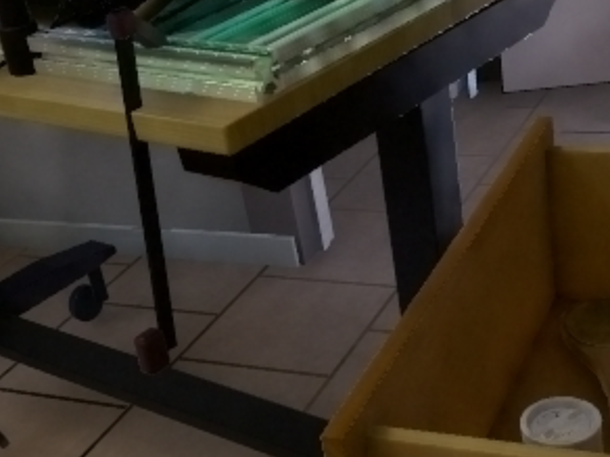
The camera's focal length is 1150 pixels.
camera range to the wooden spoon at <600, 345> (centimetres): 76
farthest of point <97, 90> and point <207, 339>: point <207, 339>
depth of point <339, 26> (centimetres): 105
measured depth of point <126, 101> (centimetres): 101
